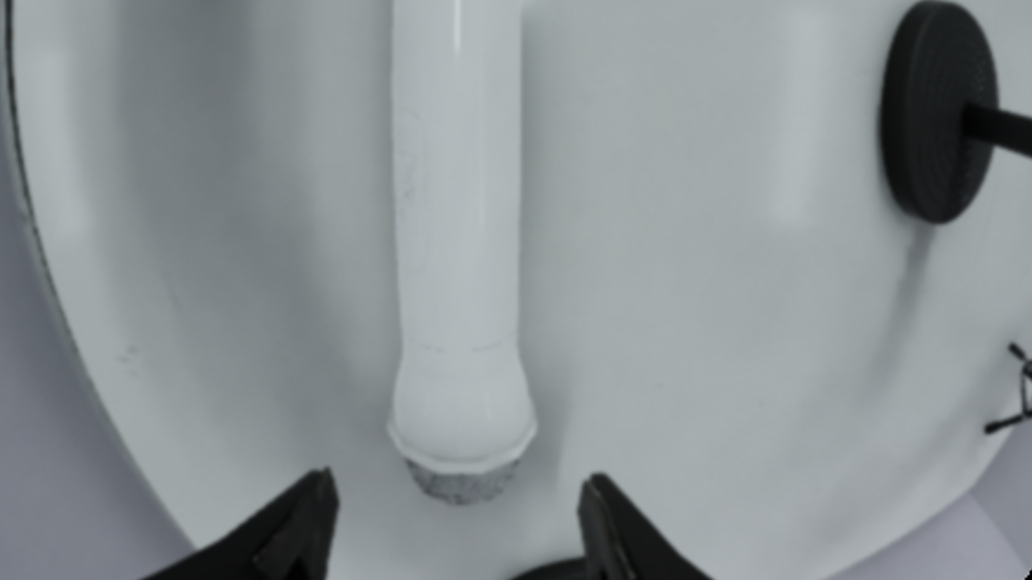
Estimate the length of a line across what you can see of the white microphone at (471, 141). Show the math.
True size ≈ 3.1 cm
Edge pixels: (394, 141), (520, 141)
Size in pixels = 520 - 394 = 126 px
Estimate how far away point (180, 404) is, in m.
0.176
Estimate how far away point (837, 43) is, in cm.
12.3
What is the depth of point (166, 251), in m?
0.146
